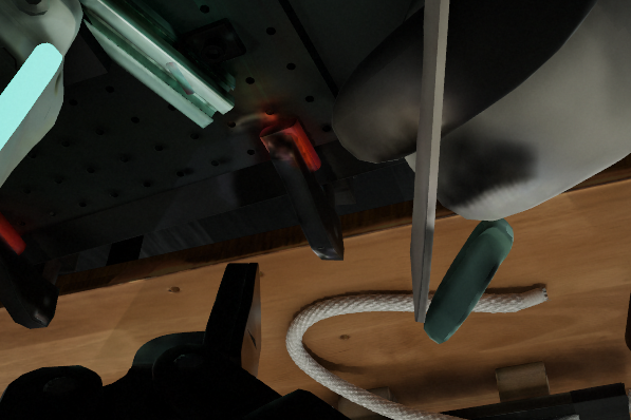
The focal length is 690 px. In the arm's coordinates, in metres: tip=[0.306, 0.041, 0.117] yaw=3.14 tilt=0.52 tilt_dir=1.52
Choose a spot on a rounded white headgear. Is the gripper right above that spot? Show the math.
Rounded white headgear: at (494, 13)
Spot straight below the gripper: (409, 72)
Offset right in the picture ≈ 0.022 m
Offset up in the picture ≈ 0.024 m
Picture right, in the arm's axes = (cos(yaw), sin(yaw)) = (cos(3.14), sin(3.14)) = (-1.000, 0.002)
Picture up, in the arm's axes = (-sin(yaw), cos(yaw)) = (-0.002, -1.000)
Move = offset right × picture right + offset up × picture up = 0.022 × (-1.000, 0.002) + 0.024 × (-0.002, -1.000) = (-0.022, -0.024) m
Goal = tip + move = (0.306, 0.041) + (-0.022, -0.024) = (0.284, 0.017) m
Length of the move = √((-0.022)² + (-0.024)²) = 0.033 m
Lined up (within 0.02 m)? 0.033 ≥ 0.02, so no
